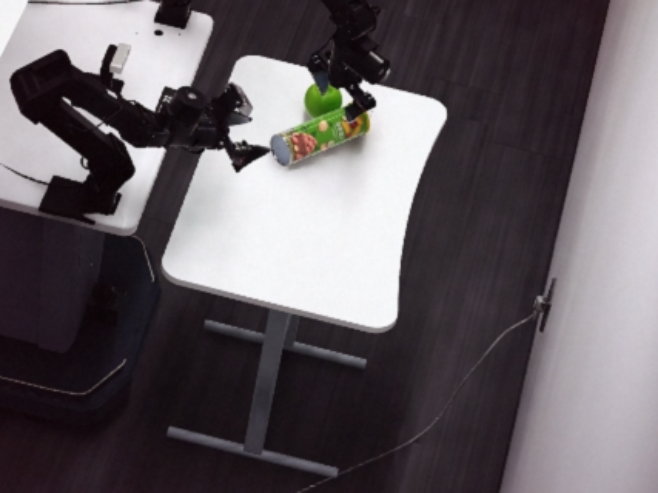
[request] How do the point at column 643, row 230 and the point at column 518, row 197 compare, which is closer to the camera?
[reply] The point at column 643, row 230
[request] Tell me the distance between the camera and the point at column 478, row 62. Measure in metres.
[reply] Roughly 5.87 meters
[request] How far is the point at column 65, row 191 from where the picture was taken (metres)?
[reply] Roughly 4.15 meters
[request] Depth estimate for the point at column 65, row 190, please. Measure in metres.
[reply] Roughly 4.15 meters
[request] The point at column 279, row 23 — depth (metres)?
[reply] Roughly 5.86 meters
